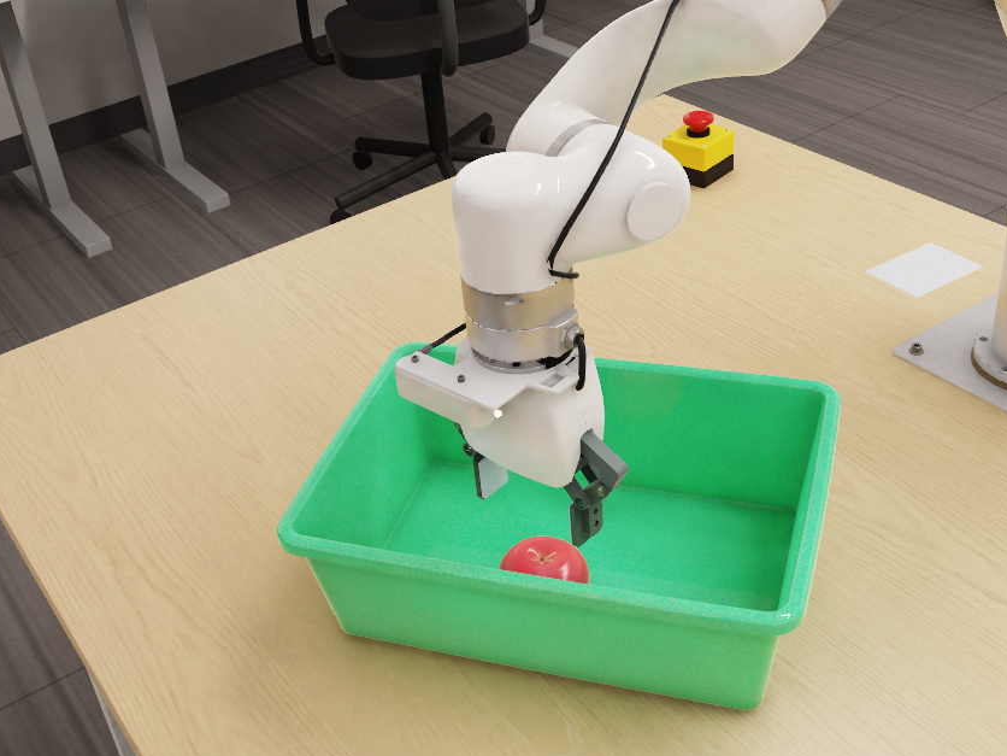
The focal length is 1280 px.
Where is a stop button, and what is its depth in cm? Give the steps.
Position in the image: (704, 144)
Endpoints: (683, 118), (724, 175)
Size in pixels = √((724 − 683)² + (175 − 118)²) = 70 px
True size ≈ 9.8 cm
Depth = focal length × true size / size in pixels = 1280 × 9.8 / 70 = 179.2 cm
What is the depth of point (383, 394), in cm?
117.5
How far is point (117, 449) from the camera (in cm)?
135.8
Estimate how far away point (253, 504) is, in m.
1.252
